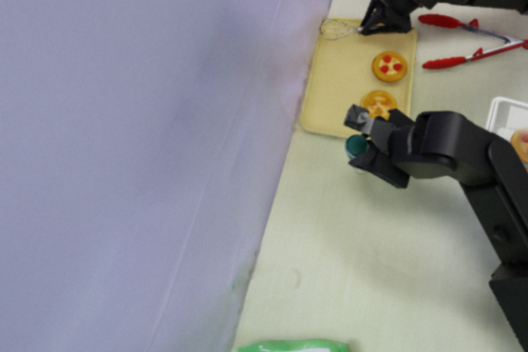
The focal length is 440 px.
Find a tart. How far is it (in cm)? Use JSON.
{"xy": [386, 70], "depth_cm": 90.2}
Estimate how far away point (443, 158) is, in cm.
54.2
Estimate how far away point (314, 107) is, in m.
0.912
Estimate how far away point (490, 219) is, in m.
0.566
